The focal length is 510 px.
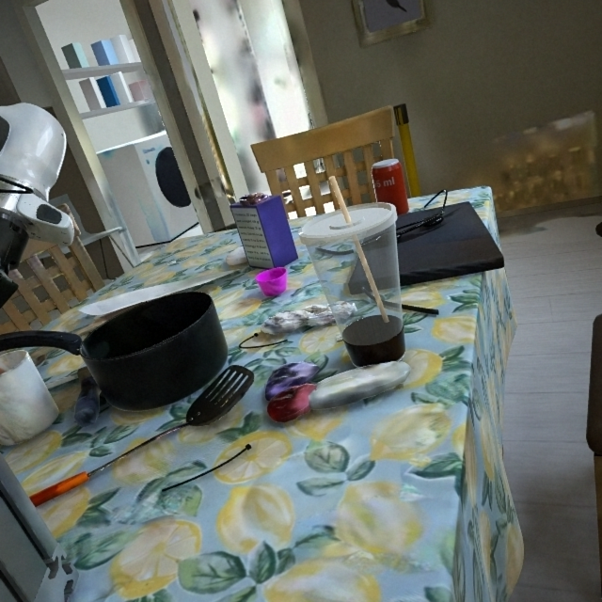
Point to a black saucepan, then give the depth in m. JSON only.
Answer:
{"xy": [140, 370], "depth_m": 0.617}

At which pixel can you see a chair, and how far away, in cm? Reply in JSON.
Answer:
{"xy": [297, 143], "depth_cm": 150.8}

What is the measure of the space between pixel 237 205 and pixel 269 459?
62.3cm

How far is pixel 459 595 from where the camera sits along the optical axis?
352 millimetres

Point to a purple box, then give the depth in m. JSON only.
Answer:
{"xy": [255, 232], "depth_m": 1.008}

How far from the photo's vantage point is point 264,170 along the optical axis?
150.7 cm

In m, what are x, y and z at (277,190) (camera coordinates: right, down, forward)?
(-0.072, -0.330, 1.517)

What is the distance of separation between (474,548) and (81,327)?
0.859 metres

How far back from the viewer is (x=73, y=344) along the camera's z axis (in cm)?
70.3

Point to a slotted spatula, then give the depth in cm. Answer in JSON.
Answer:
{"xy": [208, 412], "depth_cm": 59.5}

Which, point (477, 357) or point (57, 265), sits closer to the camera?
point (477, 357)

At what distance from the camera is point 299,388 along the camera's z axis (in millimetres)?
578

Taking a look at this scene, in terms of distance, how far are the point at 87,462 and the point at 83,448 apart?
0.035 m

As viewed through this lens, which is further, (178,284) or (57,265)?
(57,265)

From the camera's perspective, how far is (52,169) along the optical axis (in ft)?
2.337

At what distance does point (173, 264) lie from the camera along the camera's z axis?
128.0 centimetres

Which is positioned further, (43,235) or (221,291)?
(221,291)

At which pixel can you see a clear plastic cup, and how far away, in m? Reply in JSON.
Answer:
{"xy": [378, 337], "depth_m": 0.571}

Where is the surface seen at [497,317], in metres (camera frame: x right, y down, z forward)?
(0.356, 0.030, 0.922)

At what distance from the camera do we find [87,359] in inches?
24.96

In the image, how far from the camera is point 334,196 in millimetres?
1521

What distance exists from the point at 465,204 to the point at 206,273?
1.868 ft

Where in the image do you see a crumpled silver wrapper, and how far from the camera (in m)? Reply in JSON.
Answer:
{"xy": [303, 317], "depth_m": 0.738}
